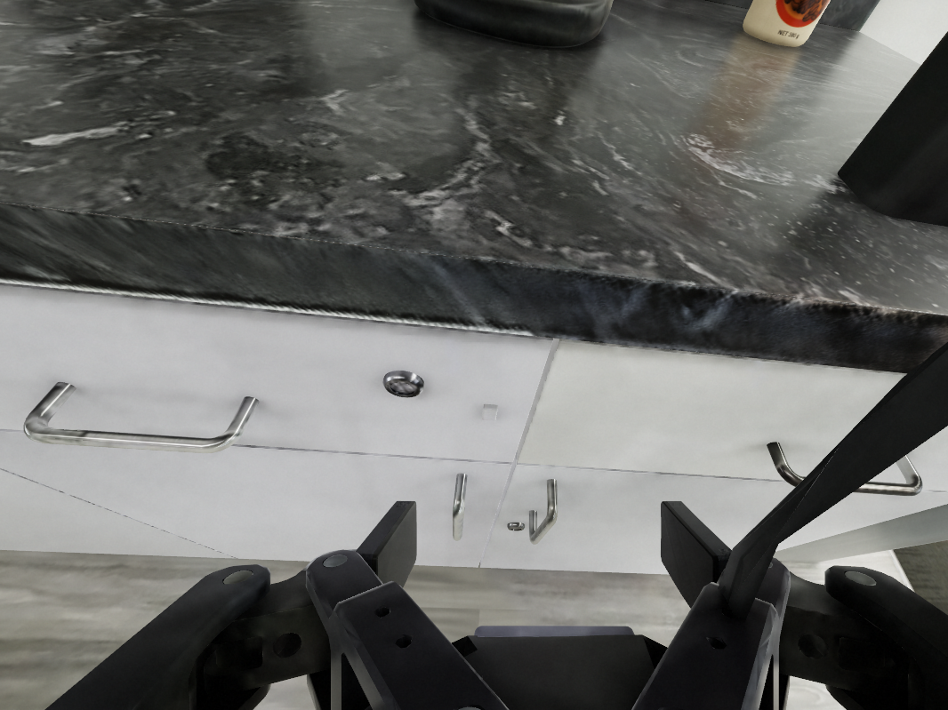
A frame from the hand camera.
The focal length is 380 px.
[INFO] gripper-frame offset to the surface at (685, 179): 3.0 in right, 5.9 in up and 1.8 in forward
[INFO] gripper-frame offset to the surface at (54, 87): 8.1 in left, 6.9 in up and 0.7 in forward
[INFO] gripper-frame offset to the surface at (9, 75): 8.8 in left, 7.1 in up and 0.7 in forward
